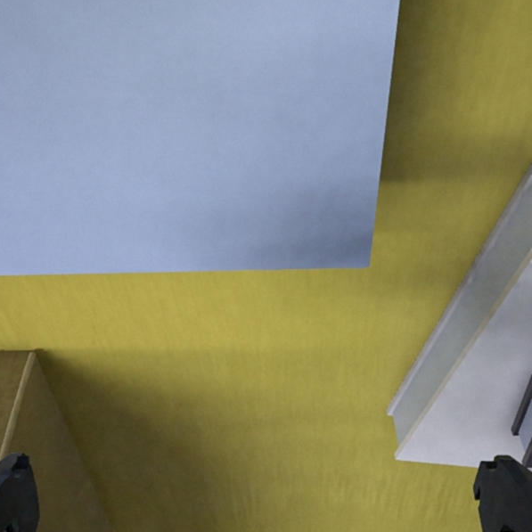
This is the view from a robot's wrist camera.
fingertip offset to the spot at pixel x=20, y=229	Left by 6.4 cm; up by 2.6 cm; forward by 6.2 cm.
fingertip offset to the spot at pixel x=273, y=6	Right by 0.3 cm; up by 8.5 cm; forward by 4.5 cm.
fingertip offset to the spot at pixel x=213, y=62	Left by 1.0 cm; up by 7.3 cm; forward by 4.8 cm.
